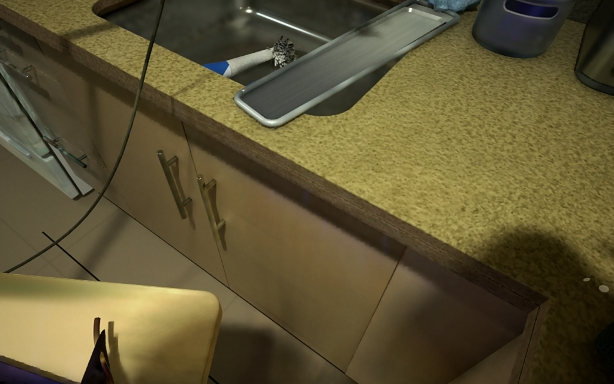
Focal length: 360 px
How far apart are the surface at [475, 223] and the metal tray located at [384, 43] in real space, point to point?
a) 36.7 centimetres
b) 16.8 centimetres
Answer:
a
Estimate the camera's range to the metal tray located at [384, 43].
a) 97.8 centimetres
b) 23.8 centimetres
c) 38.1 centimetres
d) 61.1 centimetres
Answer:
d
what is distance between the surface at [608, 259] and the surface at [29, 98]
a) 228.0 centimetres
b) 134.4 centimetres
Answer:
b
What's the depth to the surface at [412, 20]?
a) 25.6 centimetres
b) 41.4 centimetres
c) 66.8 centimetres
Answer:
c
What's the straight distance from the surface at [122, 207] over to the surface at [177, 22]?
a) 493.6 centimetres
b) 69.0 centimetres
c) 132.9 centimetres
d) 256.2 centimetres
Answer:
b
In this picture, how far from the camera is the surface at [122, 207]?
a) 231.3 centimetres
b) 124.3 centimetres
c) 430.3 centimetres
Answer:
b
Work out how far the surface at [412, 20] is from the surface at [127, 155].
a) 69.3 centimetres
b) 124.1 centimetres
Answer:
a
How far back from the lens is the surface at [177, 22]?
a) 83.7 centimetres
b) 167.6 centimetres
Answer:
a
